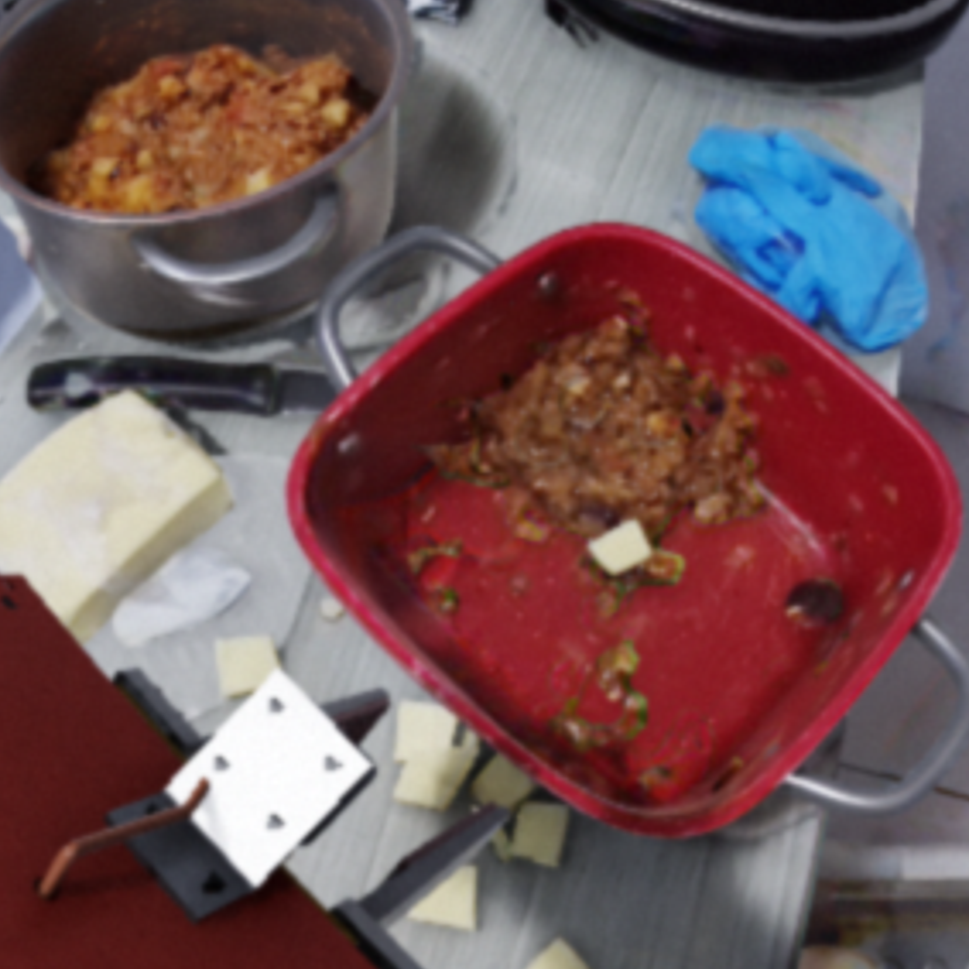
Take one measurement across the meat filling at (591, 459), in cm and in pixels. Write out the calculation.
Real size: about 12.2 cm
Opposite edges: (524, 537), (677, 361)
Apparent size = sqrt((677 - 524)^2 + (537 - 361)^2) = 233 px
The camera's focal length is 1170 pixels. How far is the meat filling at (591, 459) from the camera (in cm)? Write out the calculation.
Distance from the camera = focal length * real size / apparent size = 1170 * 12.2 / 233 = 61.3 cm
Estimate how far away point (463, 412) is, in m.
0.576
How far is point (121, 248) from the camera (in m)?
0.520
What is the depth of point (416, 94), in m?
0.719
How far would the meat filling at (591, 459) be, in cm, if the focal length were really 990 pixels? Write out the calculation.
Distance from the camera = focal length * real size / apparent size = 990 * 12.2 / 233 = 51.8 cm
